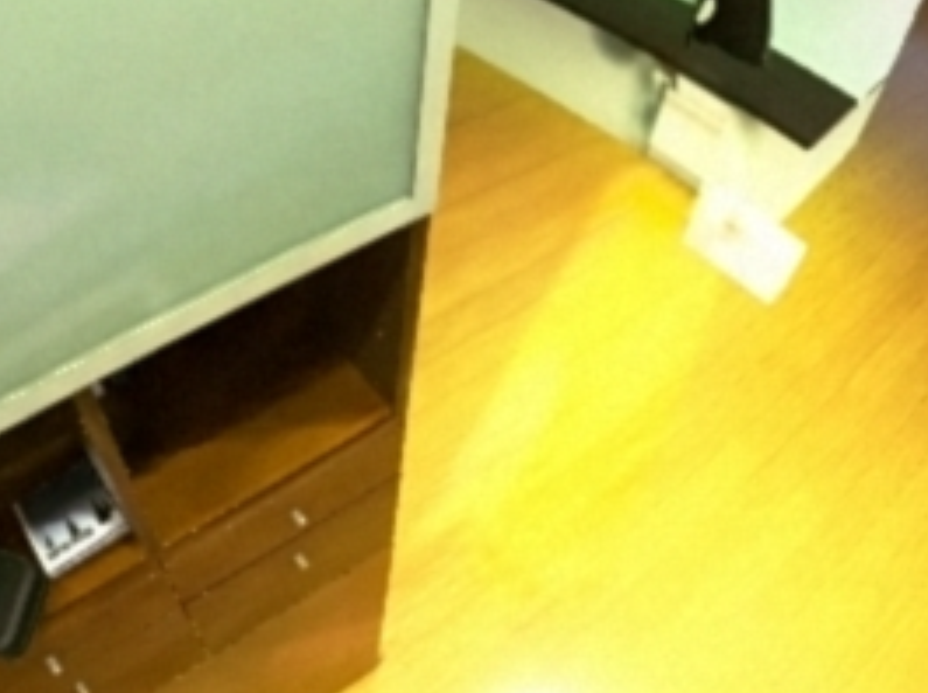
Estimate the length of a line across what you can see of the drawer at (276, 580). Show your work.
Physical size ~ 34.8 cm
Opposite edges: (195, 629), (398, 507)
Size in pixels = sqrt((398 - 195)**2 + (629 - 507)**2) = 237 px
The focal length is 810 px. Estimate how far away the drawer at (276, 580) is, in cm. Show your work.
Depth = focal length * physical size / size in pixels = 810 * 34.8 / 237 = 118.9 cm
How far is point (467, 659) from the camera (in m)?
1.89
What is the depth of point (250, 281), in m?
0.64
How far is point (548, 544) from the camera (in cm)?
208.5
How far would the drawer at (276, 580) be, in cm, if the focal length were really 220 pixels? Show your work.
Depth = focal length * physical size / size in pixels = 220 * 34.8 / 237 = 32.3 cm
